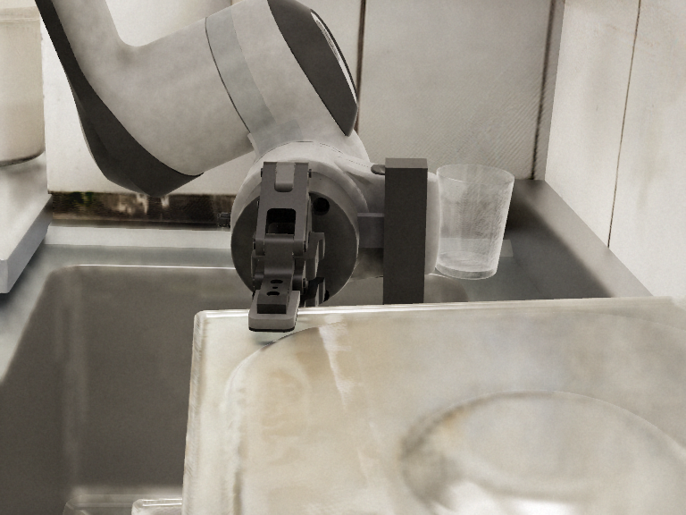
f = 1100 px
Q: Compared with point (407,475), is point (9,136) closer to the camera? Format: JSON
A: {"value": false}
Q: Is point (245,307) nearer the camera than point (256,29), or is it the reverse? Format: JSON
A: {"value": "point (256,29)"}
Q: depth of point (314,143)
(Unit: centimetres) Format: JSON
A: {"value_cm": 71.2}
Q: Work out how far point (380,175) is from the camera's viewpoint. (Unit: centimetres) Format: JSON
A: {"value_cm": 67.6}
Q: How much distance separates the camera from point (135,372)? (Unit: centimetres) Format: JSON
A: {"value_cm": 109.4}
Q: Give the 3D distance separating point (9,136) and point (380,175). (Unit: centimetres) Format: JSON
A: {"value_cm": 68.8}
